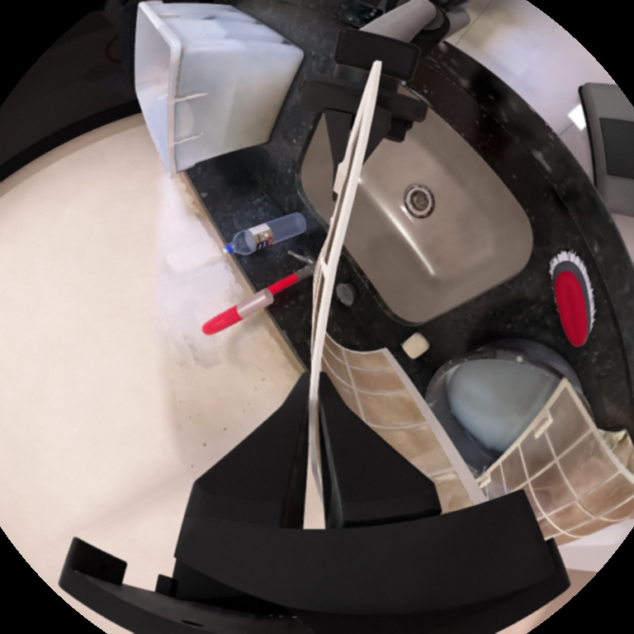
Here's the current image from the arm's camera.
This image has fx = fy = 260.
Question: Who is nearer to the camera, point <281, 181> or the cream soap bar located at <418, 339>?
Answer: the cream soap bar located at <418, 339>

Question: Estimate the extra distance from the camera to the clear plastic bottle located at <290, 225> compared with the white plastic storage box located at <215, 50>. (in mm)
Answer: 378 mm

Question: Is point <466, 468> nearer to the point the photo was taken from than point <300, 391>? (Y/N)
Answer: N

Question: Give me the range from the camera to point <558, 210>. (in mm)
Answer: 213 mm

Question: If I drew a straight line from the cream soap bar located at <418, 339> to the white plastic storage box located at <215, 50>, how long would it be? (in mm)
Answer: 688 mm

Question: From this vantage point, how far off is point <186, 543>? (in mm)
Answer: 29 mm

Question: What is the depth value of point <386, 277>? (in mm)
Answer: 628 mm

Question: Taking depth into account, what's the distance between point <558, 210> and the clear plastic bottle located at <290, 225>? (in mm)
Answer: 569 mm

